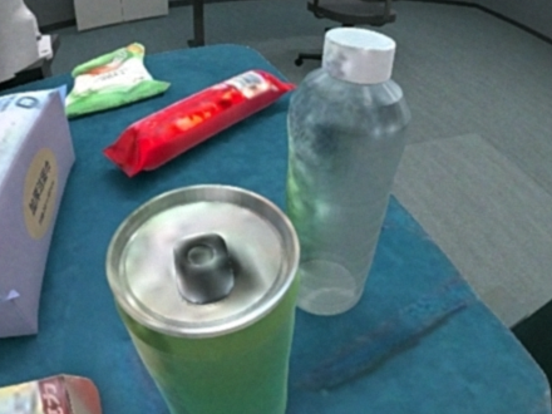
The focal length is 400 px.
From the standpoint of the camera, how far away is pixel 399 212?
33.8 cm

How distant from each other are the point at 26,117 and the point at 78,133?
0.150m

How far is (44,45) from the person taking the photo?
0.619 meters

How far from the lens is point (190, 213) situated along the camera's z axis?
0.120 m

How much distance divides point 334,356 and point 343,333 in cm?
1.9

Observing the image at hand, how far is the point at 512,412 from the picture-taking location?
0.197 meters

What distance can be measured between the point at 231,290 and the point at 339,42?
0.109m

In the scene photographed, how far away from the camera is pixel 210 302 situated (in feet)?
0.312

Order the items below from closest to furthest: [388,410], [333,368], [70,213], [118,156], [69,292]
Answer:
[388,410], [333,368], [69,292], [70,213], [118,156]

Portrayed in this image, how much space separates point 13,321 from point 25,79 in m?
0.498

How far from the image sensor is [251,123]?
0.442m

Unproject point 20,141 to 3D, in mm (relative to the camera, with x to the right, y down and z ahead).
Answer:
(-195, -51, 257)

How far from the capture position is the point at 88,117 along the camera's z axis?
454mm

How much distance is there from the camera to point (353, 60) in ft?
0.496

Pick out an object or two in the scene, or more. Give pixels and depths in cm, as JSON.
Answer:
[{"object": "clear bottle", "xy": [343, 167], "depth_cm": 17.1}, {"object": "red long snack pack", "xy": [172, 138], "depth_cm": 35.2}, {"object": "green can", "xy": [232, 333], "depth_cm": 9.2}]

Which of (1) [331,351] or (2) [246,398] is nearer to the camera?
(2) [246,398]

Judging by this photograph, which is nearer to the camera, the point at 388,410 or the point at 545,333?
the point at 388,410

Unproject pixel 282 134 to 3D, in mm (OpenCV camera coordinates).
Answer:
(7, -78, 426)
